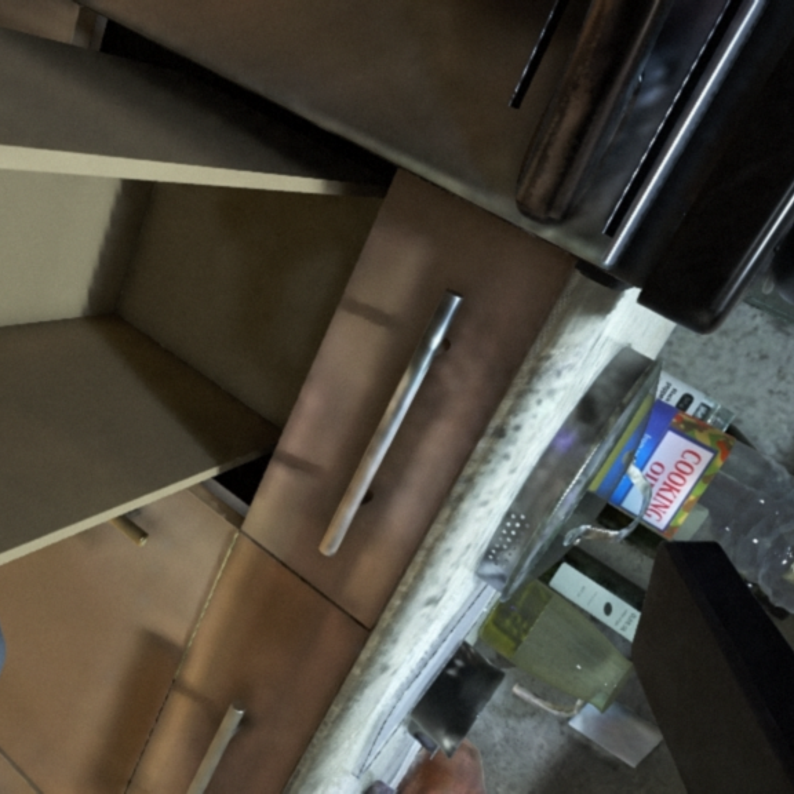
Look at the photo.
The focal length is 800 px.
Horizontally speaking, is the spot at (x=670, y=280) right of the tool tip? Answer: yes
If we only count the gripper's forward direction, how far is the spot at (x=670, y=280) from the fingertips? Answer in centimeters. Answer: 21.7
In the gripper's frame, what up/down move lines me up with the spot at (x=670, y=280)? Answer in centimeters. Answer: down: 4.3
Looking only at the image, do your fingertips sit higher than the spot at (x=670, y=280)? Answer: no
